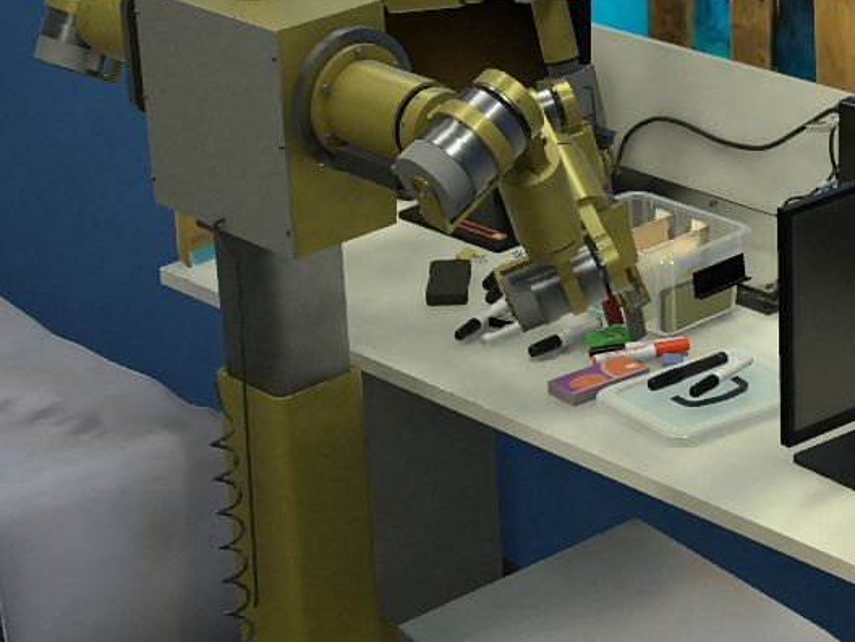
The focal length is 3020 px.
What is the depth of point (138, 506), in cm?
440.7
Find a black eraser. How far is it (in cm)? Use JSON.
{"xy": [444, 279], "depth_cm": 429.1}
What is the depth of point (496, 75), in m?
3.44
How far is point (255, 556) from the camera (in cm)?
391.5
